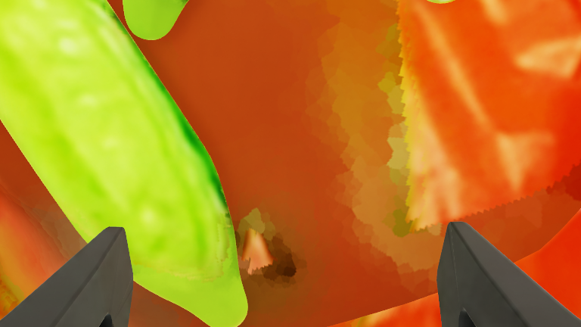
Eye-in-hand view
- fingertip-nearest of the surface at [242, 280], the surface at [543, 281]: the surface at [543, 281]
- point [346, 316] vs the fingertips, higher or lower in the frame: lower
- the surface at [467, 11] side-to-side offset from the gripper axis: 2.0 inches right
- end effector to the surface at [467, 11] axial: 3.5 inches
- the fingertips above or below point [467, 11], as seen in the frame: below
